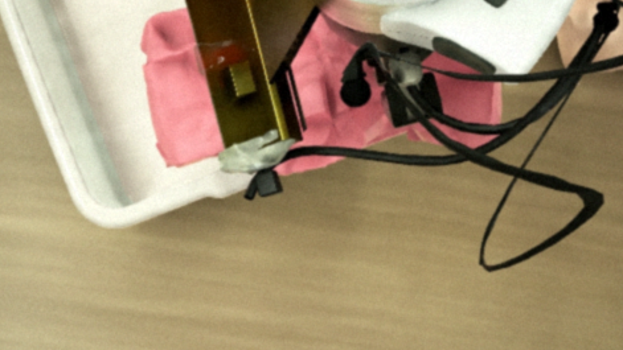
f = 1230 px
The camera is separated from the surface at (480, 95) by 73 cm.
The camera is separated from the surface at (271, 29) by 57 cm.
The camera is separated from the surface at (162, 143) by 78 cm.
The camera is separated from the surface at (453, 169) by 96 cm.
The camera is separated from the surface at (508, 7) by 54 cm.
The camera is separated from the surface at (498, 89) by 74 cm.
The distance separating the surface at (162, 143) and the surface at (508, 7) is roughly 31 cm.
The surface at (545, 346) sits 94 cm from the camera.
